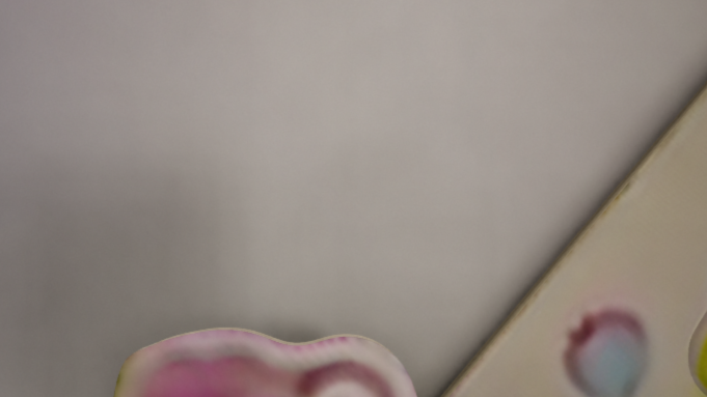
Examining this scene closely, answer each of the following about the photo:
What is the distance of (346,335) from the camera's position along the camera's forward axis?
11.7cm

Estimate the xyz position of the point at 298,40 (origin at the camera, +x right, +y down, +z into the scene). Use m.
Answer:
(-0.011, -0.031, 0.169)

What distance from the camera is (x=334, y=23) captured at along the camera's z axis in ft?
0.556

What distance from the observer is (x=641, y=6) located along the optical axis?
0.563ft

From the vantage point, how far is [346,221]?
6.62 inches

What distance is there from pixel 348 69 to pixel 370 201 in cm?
2.6

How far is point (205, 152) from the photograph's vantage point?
0.168 metres

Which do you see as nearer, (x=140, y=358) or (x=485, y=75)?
(x=140, y=358)

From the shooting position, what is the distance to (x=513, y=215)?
0.169 meters

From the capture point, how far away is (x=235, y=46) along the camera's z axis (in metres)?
0.169

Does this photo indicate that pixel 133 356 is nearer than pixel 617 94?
Yes

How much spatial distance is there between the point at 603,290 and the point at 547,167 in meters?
0.026

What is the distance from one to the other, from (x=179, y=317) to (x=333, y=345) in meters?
0.060

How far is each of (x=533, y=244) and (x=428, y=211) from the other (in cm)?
2.2

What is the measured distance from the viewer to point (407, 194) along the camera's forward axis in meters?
0.169

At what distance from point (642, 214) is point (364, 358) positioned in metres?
0.074

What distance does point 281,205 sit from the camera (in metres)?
0.168

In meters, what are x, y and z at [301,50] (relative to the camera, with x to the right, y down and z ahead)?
(-0.010, -0.029, 0.169)

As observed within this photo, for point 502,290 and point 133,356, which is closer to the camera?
point 133,356

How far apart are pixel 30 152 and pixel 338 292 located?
66 mm

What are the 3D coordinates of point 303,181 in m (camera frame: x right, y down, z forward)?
(-0.010, -0.003, 0.168)
